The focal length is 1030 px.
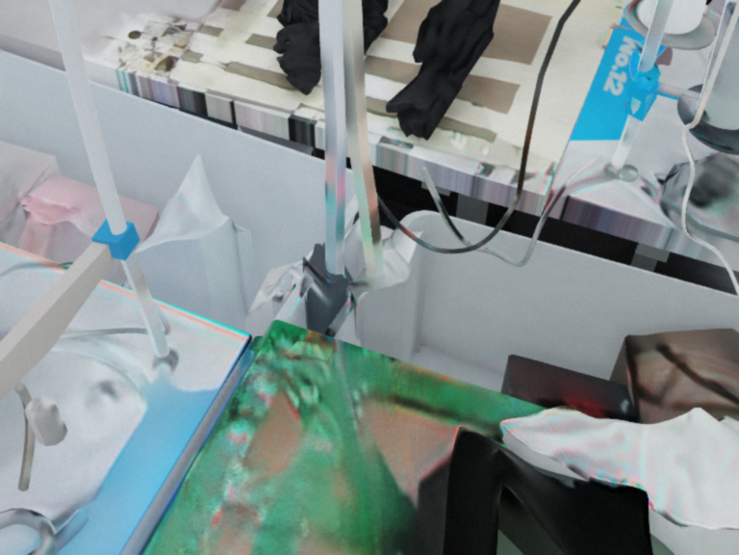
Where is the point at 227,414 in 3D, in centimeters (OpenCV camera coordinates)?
(-16.5, 15.9, 119.4)

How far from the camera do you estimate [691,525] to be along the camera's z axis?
42.11 inches

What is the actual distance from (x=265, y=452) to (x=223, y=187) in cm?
59.7

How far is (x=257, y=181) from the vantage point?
5.261 ft

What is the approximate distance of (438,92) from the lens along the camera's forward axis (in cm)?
146.4

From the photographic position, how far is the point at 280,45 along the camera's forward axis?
1.566 m

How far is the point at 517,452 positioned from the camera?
115.4 centimetres

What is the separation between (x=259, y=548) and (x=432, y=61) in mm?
735

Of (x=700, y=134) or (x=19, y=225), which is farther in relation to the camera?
(x=19, y=225)

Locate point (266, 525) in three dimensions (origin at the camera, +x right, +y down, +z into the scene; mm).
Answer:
(-112, 268, 1112)

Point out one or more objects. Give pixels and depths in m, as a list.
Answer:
- black garment (455, 48): 1.465 m

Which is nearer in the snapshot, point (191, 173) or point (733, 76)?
point (733, 76)

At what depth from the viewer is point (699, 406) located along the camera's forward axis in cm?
134.0

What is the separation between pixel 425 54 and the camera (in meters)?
1.473

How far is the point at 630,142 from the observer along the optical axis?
4.556ft

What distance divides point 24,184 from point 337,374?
2.253ft

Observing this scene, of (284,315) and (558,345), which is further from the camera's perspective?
(558,345)

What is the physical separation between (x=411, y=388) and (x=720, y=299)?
47.4 centimetres
